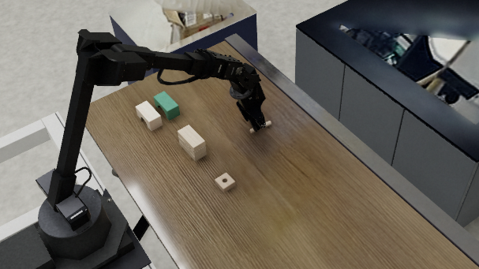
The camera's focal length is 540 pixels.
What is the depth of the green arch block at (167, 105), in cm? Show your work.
True size: about 6.6 cm
Opposite edges: (156, 94), (177, 116)
Size in pixels = sqrt((177 - 156)^2 + (116 - 94)^2) = 30 px
Distance from the camera = focal length * true size / size in pixels = 540 * 6.6 / 30 = 118.8 cm
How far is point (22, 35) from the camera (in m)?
2.709
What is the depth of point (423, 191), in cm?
164.3
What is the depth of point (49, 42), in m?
2.649
